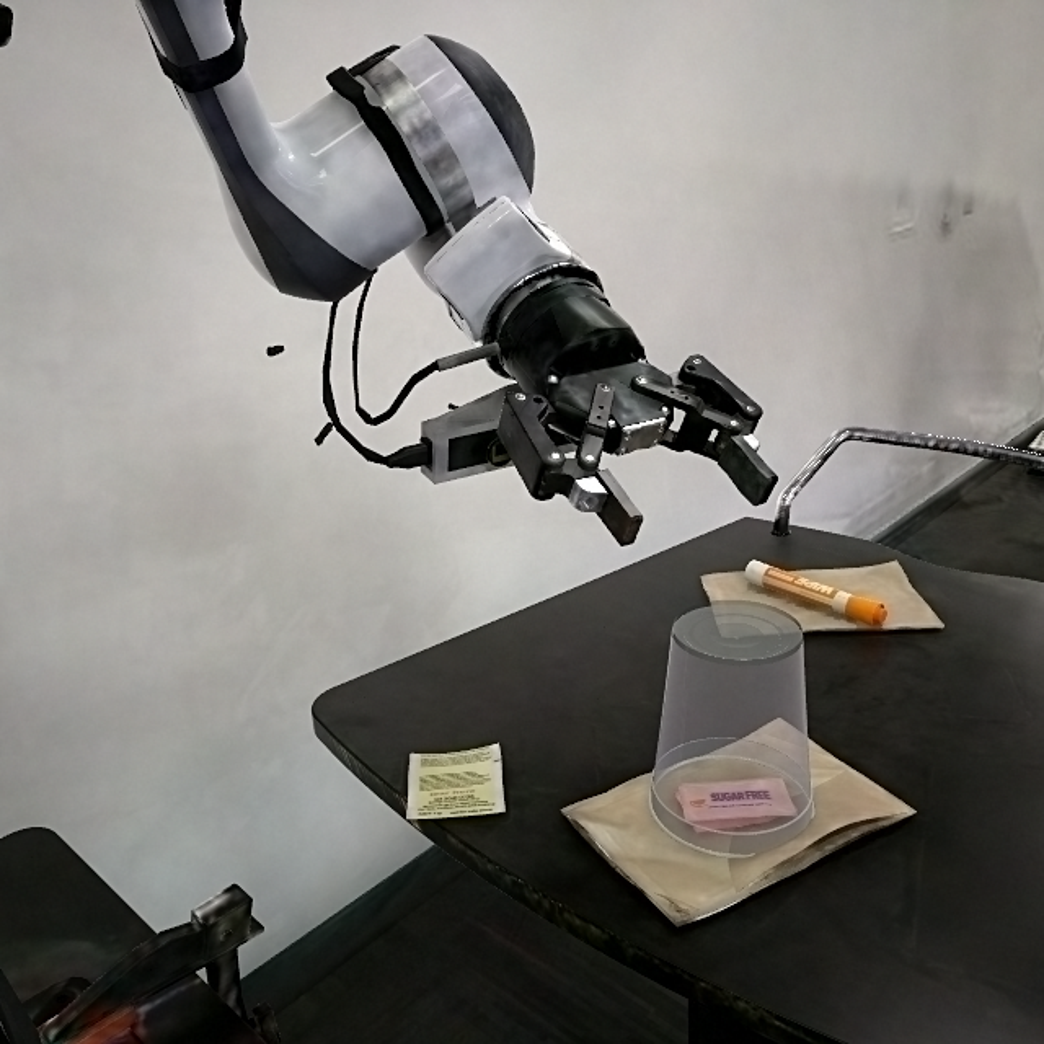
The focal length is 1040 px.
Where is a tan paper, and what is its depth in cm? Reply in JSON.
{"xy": [840, 811], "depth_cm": 57.4}
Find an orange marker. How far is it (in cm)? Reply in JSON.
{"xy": [790, 583], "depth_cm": 82.2}
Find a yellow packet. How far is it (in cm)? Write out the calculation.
Location: (437, 798)
Endpoints: (408, 786), (502, 778)
Size in pixels = √((502 - 408)² + (786 - 778)²) = 94 px
Actual size ≈ 5.6 cm
Distance = focal length × actual size / size in pixels = 1040 × 5.6 / 94 = 62.0 cm
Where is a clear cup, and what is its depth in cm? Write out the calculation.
Location: (741, 801)
Endpoints: (730, 600), (730, 857)
Size in pixels = 857 - 600 = 257 px
Actual size ≈ 13.6 cm
Distance = focal length × actual size / size in pixels = 1040 × 13.6 / 257 = 55.0 cm
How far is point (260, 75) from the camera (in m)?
1.276
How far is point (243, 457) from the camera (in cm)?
139.0
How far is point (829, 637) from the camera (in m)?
0.772
